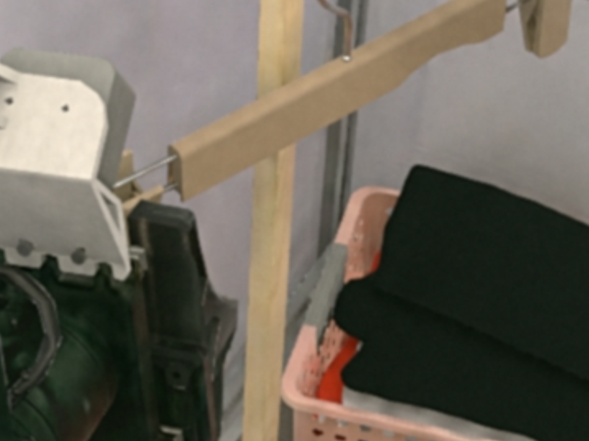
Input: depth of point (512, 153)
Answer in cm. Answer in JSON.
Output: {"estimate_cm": 142.6}
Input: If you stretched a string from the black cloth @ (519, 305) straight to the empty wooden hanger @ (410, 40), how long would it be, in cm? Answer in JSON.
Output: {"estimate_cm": 47.0}
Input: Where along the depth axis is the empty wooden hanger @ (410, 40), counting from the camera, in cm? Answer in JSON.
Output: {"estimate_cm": 90.7}
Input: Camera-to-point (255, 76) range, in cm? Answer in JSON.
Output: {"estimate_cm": 130.0}
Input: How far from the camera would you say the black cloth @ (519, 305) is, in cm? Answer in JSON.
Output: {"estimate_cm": 134.6}
